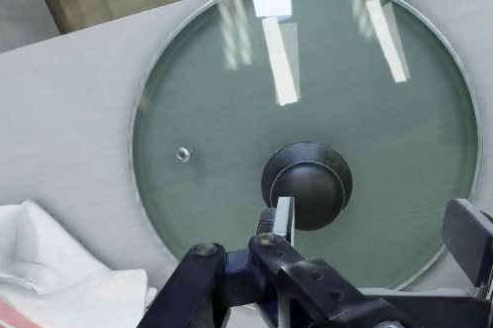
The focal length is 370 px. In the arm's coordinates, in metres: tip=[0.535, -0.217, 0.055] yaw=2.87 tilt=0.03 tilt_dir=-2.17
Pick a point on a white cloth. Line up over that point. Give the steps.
White cloth: at (18, 323)
Spot straight below the gripper: (347, 164)
Error right in the image ≈ -0.219 m
Error up in the image ≈ -0.104 m
Image right, in the arm's axes = (cos(yaw), sin(yaw)) = (cos(2.87), sin(2.87)) = (-0.963, 0.268)
Image up, in the arm's axes = (-sin(yaw), cos(yaw)) = (-0.268, -0.963)
Move = error right × image right + error up × image up = -0.219 × (-0.963, 0.268) + (-0.104) × (-0.268, -0.963) = (0.239, 0.041) m
Target = tip + move = (0.535, -0.217) + (0.239, 0.041) = (0.774, -0.176) m
Distance to move = √(0.239² + 0.041²) = 0.242 m
Already lined up (within 0.02 m)? 0.242 ≥ 0.02, so no
